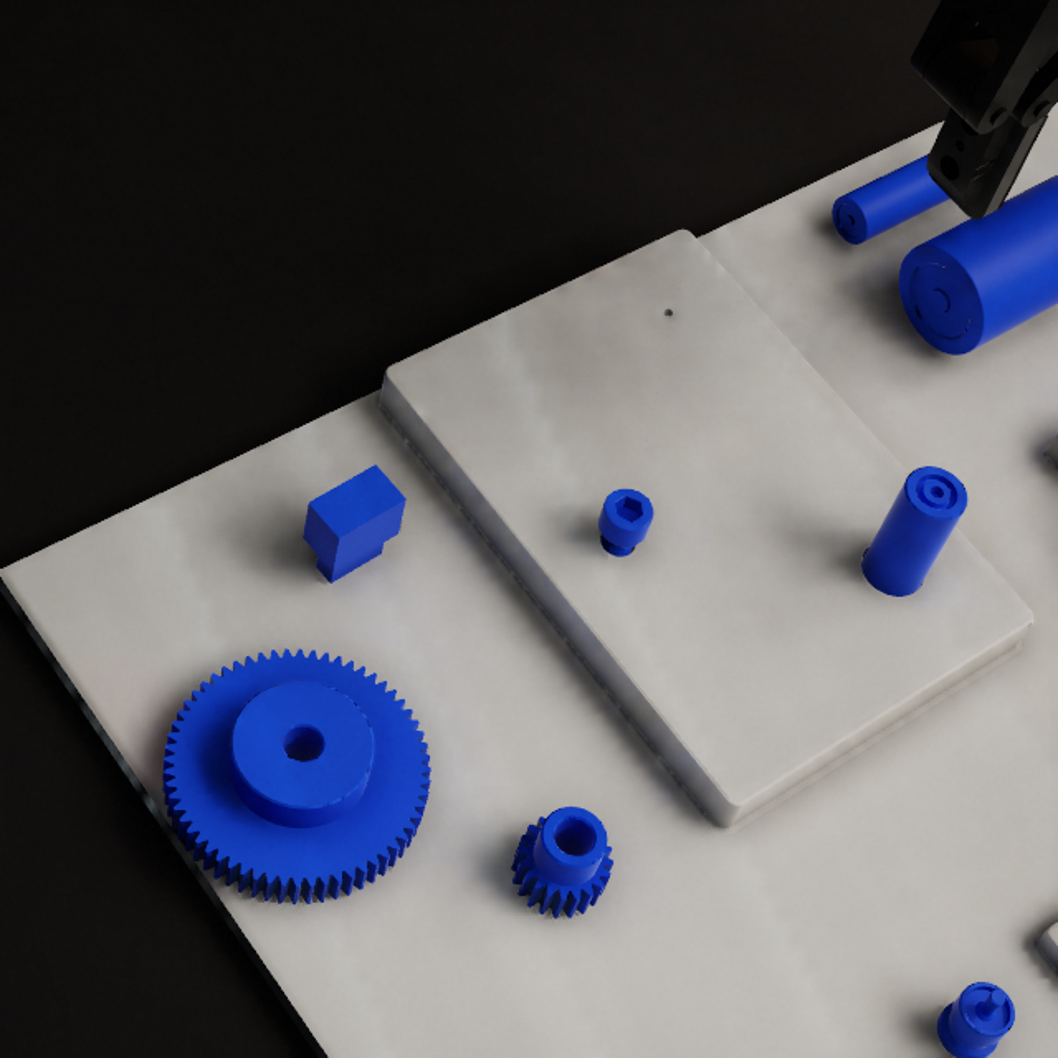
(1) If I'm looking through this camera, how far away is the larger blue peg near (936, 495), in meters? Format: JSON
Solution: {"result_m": 0.566}
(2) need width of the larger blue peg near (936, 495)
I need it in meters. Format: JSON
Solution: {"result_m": 0.016}
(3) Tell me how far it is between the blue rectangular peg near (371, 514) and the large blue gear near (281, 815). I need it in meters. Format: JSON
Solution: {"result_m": 0.080}
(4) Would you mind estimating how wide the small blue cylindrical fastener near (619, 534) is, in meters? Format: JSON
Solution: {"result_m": 0.013}
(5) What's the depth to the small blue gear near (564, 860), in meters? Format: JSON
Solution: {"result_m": 0.522}
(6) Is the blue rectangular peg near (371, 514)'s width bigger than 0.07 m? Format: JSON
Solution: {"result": false}
